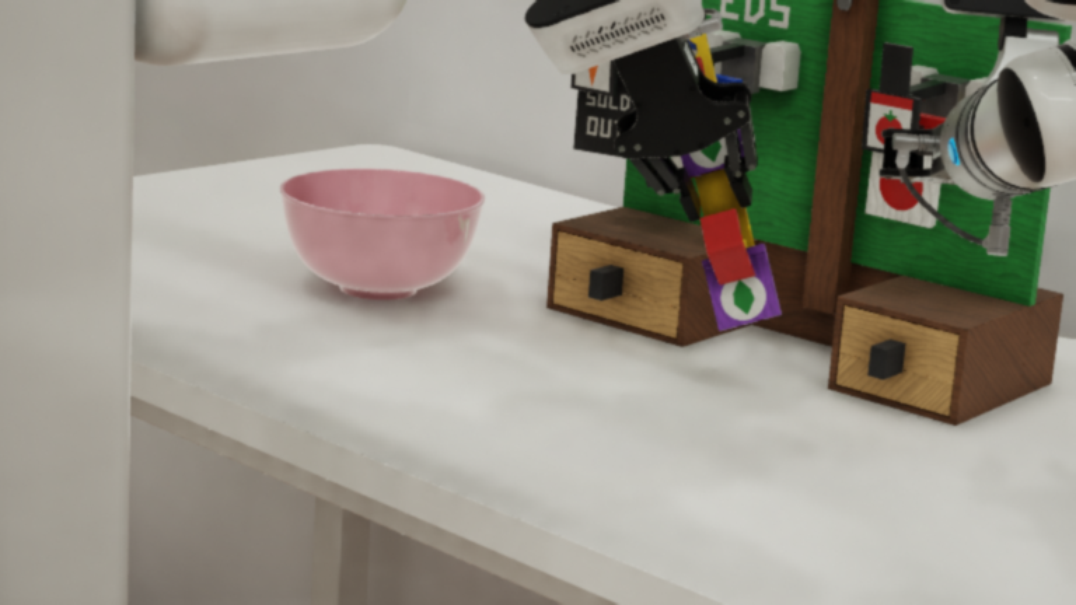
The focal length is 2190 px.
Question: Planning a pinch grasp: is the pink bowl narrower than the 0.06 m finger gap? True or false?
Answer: False.

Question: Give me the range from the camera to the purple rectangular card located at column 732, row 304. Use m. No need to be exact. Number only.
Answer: 1.4

